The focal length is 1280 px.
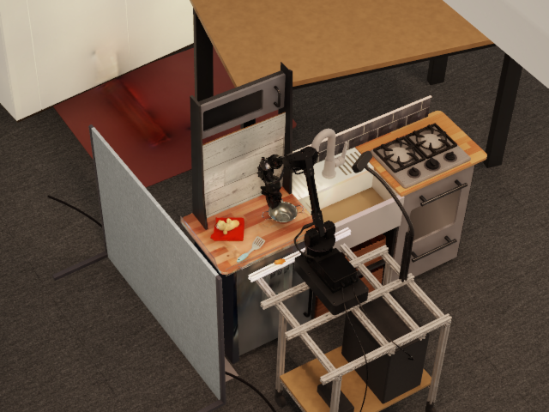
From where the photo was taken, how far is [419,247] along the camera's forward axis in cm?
466.1

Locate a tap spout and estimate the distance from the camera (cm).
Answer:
(332, 133), 426.7 cm

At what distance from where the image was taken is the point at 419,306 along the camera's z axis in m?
4.698

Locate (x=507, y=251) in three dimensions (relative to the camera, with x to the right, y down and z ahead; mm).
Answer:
(892, 176, 4903)

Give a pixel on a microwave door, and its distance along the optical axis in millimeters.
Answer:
(232, 111), 4014 millimeters

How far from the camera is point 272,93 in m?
4.057

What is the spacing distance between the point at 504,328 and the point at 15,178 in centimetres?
200.3

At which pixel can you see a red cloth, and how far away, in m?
(220, 237), 4.185 m

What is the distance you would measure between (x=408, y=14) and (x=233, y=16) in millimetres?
652

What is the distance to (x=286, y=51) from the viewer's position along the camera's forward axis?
15.046 feet

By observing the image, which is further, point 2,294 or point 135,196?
point 2,294

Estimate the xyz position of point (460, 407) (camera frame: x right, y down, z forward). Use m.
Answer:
(0.637, 0.690, 4.389)

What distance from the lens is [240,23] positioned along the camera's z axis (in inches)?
184.80

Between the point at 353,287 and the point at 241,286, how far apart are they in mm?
427

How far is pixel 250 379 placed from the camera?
4.444 metres

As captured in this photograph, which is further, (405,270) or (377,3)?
(377,3)

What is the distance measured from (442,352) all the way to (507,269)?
0.833 metres

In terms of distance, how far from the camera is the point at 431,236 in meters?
4.654

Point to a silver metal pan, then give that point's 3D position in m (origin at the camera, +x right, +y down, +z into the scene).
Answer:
(278,215), at (0.013, 0.030, 4.240)

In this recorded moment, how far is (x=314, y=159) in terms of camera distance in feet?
12.837
